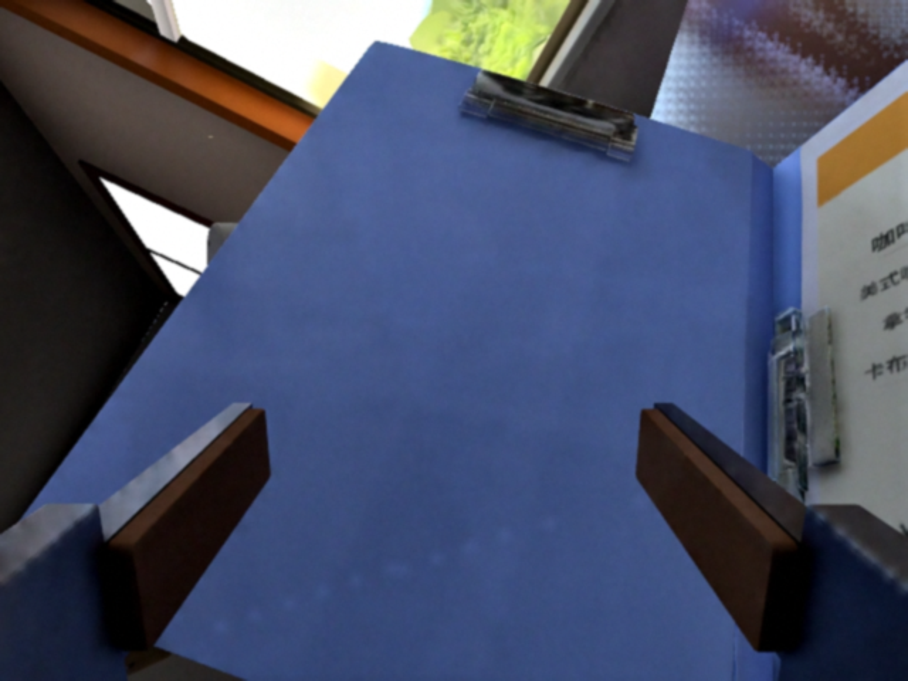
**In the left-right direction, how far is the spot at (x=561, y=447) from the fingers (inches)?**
1.6 inches to the right

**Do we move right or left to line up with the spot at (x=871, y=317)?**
right

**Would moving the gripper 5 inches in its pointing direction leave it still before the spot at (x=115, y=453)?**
no

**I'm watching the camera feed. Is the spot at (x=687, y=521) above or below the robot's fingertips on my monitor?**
below

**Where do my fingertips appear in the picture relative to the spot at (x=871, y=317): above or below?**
below

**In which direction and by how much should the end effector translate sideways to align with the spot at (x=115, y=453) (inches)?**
4.6 inches to the left

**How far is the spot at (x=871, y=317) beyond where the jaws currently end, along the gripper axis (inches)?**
approx. 4.2 inches

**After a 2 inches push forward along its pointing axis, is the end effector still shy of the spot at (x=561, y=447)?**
yes

